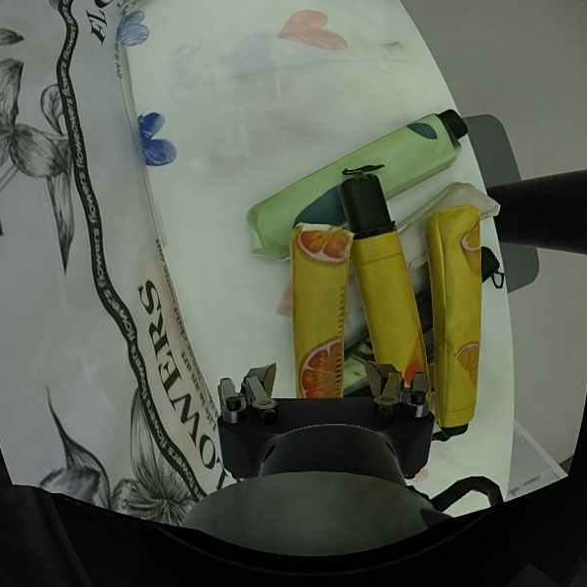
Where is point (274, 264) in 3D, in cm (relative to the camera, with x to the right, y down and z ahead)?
(-2.2, -3.3, 34.5)

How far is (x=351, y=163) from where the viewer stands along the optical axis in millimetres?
277

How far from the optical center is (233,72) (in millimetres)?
301

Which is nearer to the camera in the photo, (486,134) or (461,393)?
(461,393)

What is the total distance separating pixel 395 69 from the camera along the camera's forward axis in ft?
0.95

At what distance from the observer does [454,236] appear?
23.5cm

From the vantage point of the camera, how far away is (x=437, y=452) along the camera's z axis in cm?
38.7

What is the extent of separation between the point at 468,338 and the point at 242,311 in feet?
0.82

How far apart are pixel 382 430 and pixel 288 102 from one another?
13.41 inches

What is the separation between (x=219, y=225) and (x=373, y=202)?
0.589 ft

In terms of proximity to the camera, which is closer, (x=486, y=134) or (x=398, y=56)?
(x=398, y=56)

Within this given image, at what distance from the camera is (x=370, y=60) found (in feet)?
0.95

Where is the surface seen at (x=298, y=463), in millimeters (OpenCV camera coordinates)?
(1, 45, 73)

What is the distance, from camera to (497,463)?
1.282 feet

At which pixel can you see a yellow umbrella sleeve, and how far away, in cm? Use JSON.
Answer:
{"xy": [321, 343], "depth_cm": 25.7}

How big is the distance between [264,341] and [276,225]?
143 millimetres

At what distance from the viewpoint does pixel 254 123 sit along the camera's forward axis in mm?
314

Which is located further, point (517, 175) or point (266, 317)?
point (517, 175)
